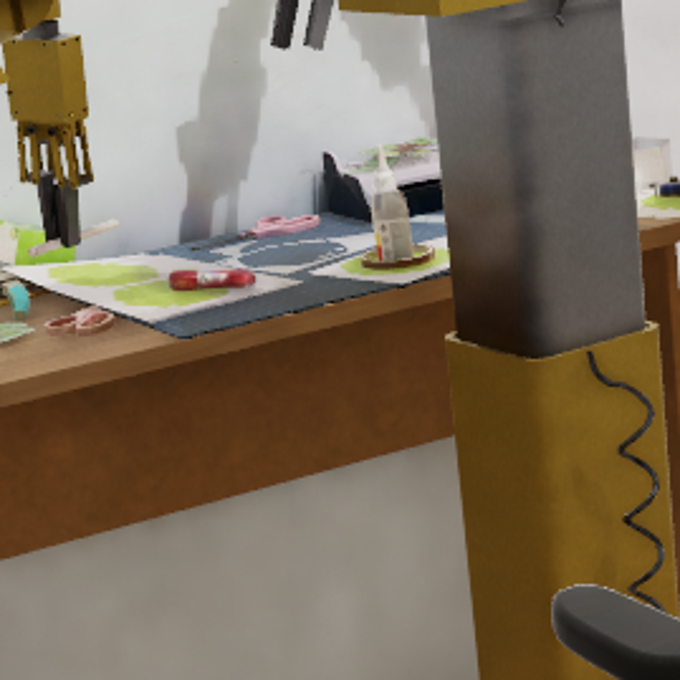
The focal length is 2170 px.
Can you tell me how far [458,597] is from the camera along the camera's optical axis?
3.119 metres

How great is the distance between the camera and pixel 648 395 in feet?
6.941

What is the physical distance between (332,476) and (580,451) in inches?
36.93

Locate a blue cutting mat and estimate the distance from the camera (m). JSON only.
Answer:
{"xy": [266, 309], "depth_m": 2.401}

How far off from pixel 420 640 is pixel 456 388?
40.01 inches

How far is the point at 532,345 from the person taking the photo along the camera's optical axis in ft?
6.730

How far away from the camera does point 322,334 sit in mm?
2860

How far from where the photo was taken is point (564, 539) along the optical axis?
82.22 inches

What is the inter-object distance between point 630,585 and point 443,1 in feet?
1.958

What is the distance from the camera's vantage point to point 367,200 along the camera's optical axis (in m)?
2.775

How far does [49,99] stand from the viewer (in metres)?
2.390

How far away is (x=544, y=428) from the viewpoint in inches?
81.03

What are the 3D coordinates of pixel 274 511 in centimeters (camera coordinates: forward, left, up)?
(295.0, 9.0, -23.4)

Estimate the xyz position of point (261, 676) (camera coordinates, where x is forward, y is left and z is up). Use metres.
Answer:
(2.985, 0.108, -0.465)
